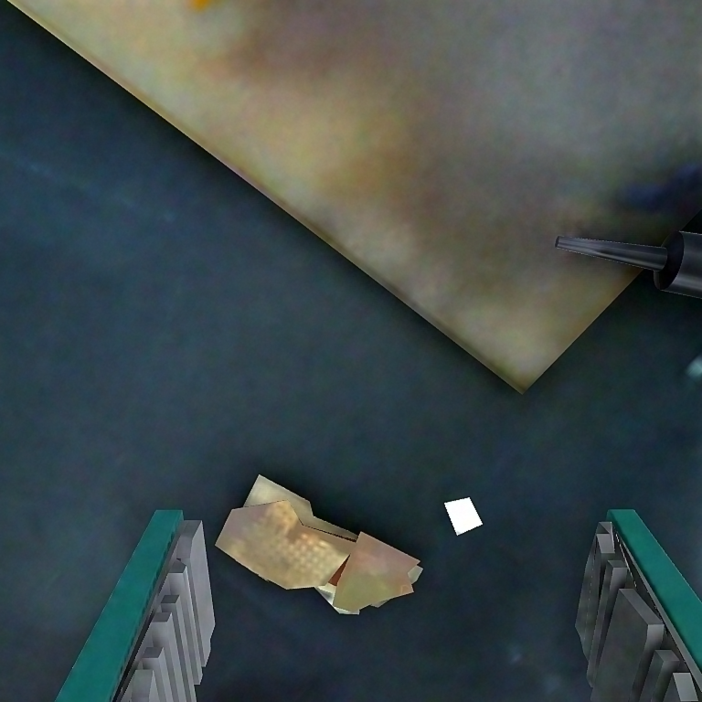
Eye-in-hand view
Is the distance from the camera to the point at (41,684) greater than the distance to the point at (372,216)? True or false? true
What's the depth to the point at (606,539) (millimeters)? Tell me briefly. It's about 90 millimeters away.
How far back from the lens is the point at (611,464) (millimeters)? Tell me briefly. Around 126 millimeters.
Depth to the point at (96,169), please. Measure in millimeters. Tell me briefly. Close to 122 millimeters.
